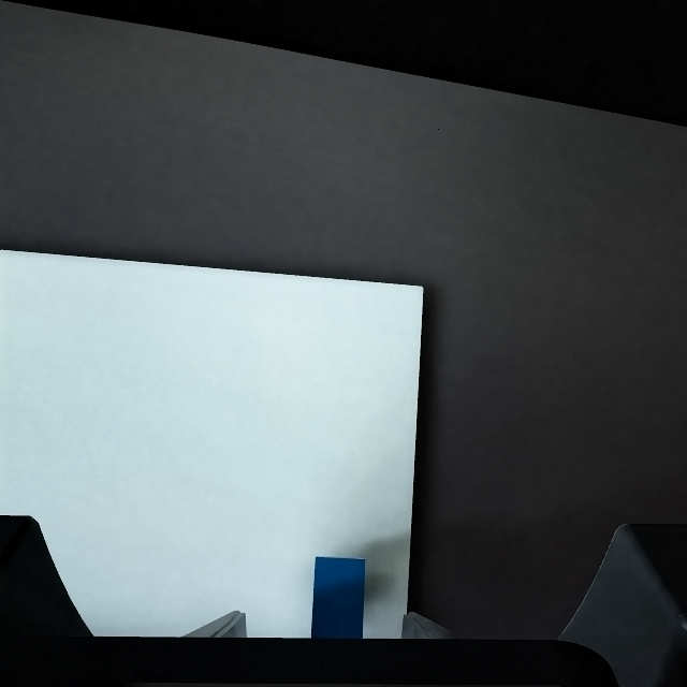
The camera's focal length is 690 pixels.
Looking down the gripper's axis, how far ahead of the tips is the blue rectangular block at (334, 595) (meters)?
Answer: That'd be 0.005 m.
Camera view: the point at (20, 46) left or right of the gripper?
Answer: I'd say left.
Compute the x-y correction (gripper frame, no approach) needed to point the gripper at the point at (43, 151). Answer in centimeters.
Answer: Move 9.2 cm to the left and 8.0 cm up.
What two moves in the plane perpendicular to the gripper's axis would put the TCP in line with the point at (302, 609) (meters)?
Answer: The alignment correction needed for the point at (302, 609) in gripper coordinates is 0.006 m to the left and 0.018 m down.
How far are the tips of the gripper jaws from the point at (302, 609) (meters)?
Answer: Around 0.028 m to the point at (302, 609).
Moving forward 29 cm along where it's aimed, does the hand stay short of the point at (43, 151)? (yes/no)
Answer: no
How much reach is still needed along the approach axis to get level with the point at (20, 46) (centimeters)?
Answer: About 15.0 cm.
